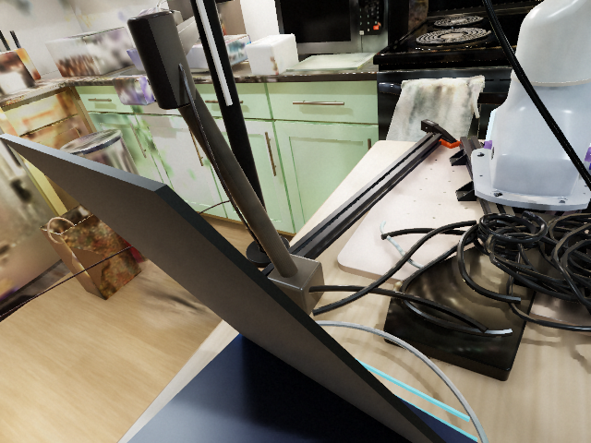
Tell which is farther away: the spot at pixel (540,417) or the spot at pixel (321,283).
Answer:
It's the spot at pixel (321,283).
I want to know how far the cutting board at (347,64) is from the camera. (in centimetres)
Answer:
Depth: 116.6 centimeters.
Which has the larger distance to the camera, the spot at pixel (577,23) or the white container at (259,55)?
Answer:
I think the white container at (259,55).
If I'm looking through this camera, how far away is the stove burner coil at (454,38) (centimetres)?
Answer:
Roughly 96.4 centimeters from the viewpoint.
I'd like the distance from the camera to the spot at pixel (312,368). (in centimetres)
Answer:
Depth: 25.3 centimeters.
